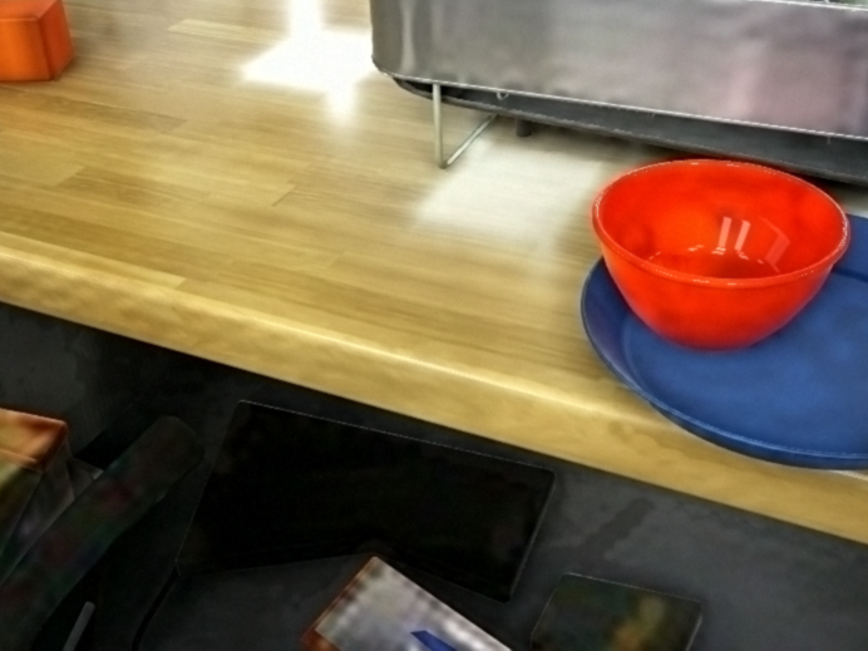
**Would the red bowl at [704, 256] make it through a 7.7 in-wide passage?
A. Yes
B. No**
A.

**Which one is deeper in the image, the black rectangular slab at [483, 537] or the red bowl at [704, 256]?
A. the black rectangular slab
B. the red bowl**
A.

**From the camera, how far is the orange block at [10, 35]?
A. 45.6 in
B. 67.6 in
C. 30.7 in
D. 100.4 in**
C.

